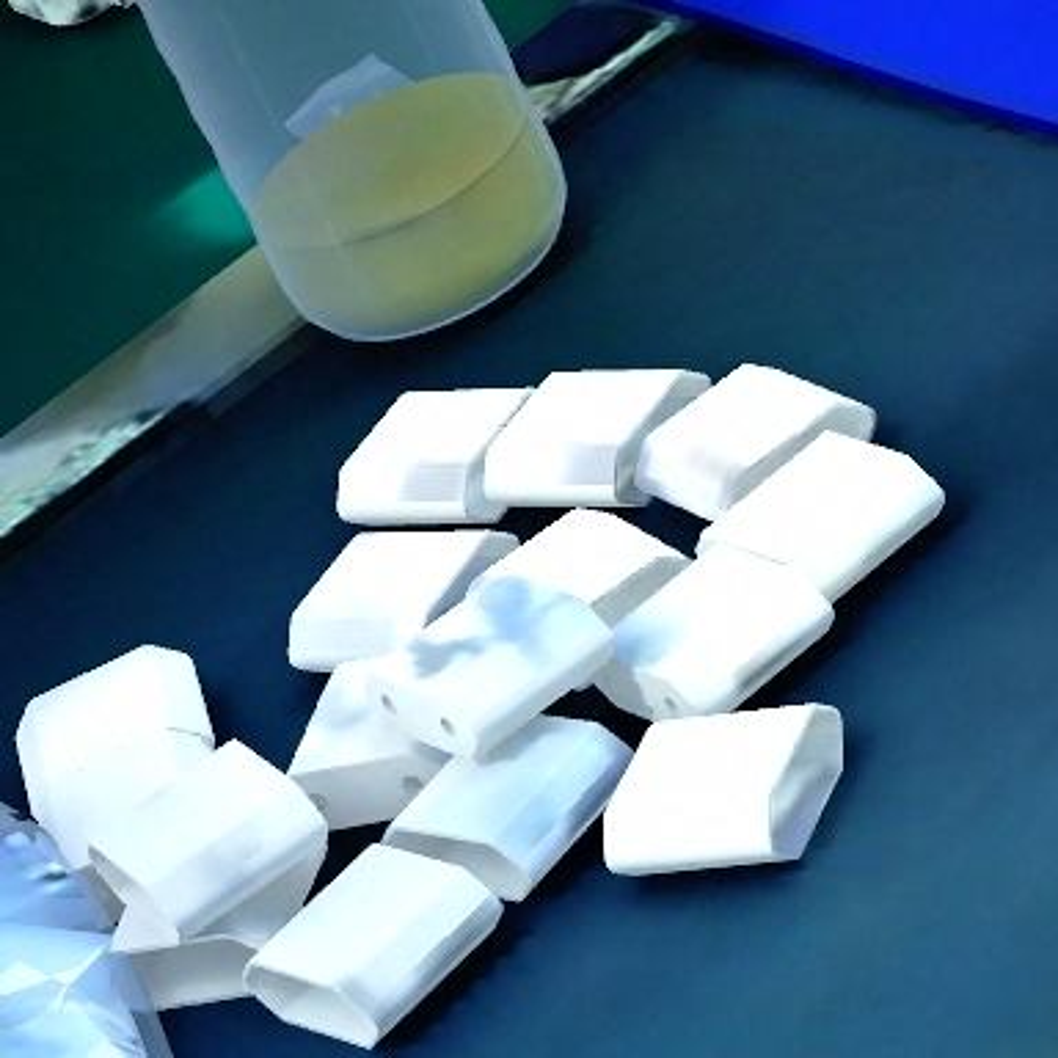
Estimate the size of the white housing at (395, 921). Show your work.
Real size ≈ 3.9 cm
Edges: (289, 1023), (455, 865)
Size in the image = √((455 − 289)² + (1023 − 865)²) = 229 px
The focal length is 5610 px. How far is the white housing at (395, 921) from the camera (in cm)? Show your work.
Distance from the camera = focal length × real size ÷ size in the image = 5610 × 3.9 ÷ 229 = 95.5 cm
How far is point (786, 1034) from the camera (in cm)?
87.5
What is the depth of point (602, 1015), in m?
0.899
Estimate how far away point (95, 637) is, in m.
1.067
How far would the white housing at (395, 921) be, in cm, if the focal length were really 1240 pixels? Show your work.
Distance from the camera = focal length × real size ÷ size in the image = 1240 × 3.9 ÷ 229 = 21.1 cm
